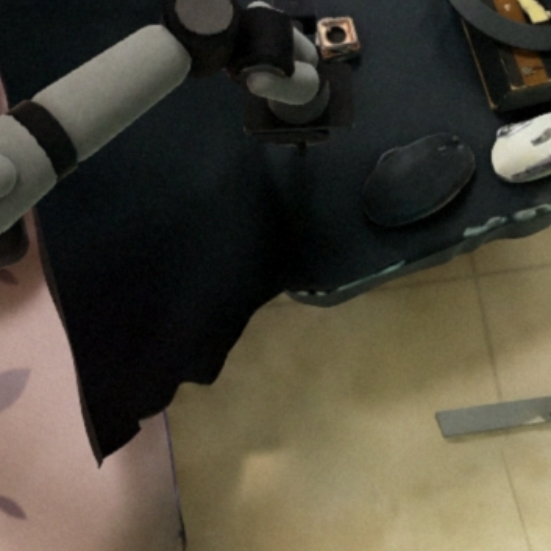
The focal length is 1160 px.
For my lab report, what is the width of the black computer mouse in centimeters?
7.3 cm
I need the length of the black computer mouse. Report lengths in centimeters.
12.4 cm
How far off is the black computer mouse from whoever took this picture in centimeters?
114.9 cm
